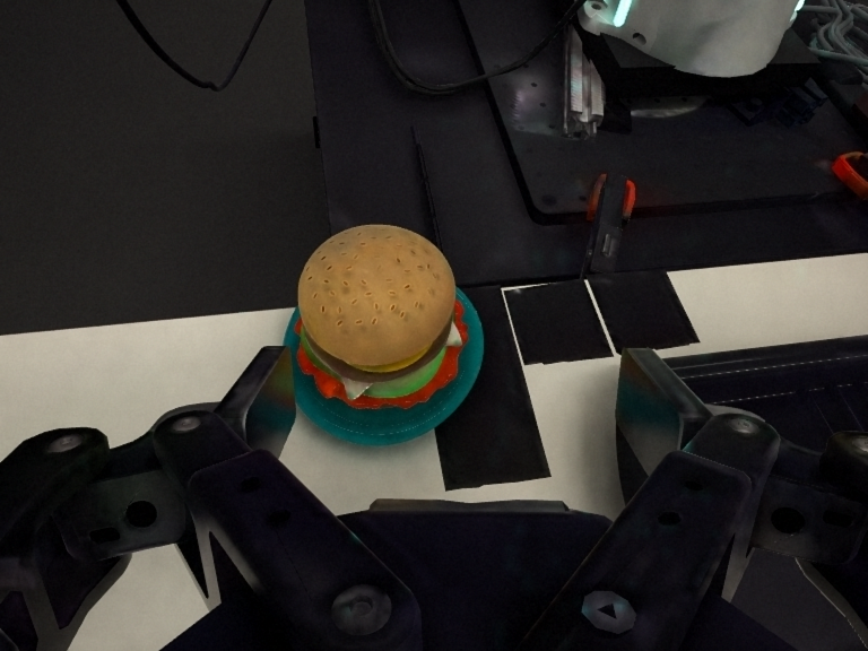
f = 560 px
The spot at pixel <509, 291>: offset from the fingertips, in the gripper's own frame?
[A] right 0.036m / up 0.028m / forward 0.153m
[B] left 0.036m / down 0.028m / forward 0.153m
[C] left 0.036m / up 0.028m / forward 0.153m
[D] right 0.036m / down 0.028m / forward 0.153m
[D]
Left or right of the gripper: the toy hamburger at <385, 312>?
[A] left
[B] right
[A]
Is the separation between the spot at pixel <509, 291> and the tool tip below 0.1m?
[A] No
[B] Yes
[A]
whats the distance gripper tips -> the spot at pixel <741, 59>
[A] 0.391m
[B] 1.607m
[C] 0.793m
[A]
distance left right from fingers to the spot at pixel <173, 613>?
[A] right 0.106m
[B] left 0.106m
[B]
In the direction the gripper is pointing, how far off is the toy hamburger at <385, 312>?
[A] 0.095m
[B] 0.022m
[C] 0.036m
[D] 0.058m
[D]
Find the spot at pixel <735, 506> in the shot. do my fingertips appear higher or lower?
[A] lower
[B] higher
[B]
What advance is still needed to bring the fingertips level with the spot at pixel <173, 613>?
0.017m.
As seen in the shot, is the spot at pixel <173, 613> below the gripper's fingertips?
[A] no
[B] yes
[B]
